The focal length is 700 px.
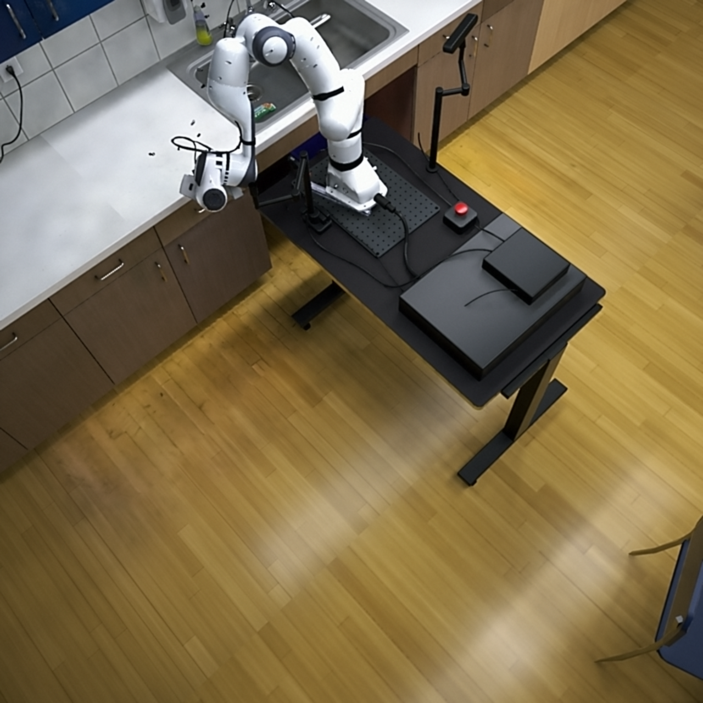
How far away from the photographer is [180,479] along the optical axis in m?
2.880

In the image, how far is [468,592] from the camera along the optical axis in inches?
103.58

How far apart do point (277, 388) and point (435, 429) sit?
703 millimetres

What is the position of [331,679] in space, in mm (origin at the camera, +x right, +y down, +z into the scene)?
(-71, 1166, 2509)

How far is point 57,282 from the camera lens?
2.324 metres

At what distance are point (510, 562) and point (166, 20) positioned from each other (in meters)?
2.400

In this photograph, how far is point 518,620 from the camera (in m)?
2.577

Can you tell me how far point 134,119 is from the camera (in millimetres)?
2665

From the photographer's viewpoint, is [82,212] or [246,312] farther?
[246,312]

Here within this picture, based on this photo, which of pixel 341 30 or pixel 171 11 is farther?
pixel 341 30

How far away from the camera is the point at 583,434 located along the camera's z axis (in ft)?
9.540

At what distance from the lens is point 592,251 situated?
10.954 ft

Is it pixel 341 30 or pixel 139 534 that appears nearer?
pixel 139 534

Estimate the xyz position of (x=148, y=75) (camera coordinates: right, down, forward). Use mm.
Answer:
(-800, -1088, 2777)

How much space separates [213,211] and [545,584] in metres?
1.798

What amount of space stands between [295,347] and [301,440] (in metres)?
0.441

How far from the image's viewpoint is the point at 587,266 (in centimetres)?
330.0

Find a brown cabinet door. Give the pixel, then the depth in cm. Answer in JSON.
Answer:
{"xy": [65, 374], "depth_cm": 271.1}
